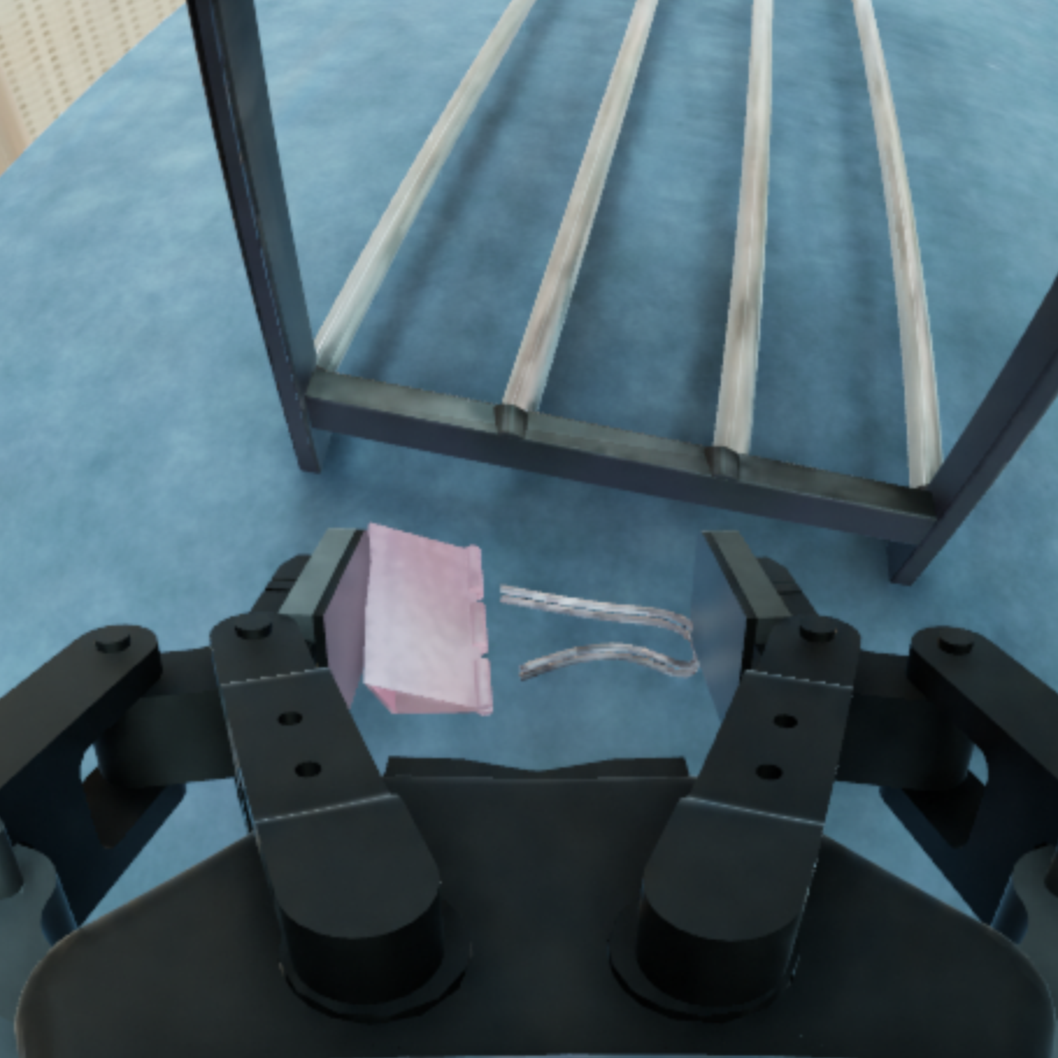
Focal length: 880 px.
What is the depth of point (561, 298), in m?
0.258
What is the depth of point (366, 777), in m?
0.073
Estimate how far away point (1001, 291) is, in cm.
31.2
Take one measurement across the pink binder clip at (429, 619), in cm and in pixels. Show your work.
Physical size ≈ 3.2 cm
Endpoints: (429, 540), (429, 713)
Size in the image = 713 − 540 = 173 px
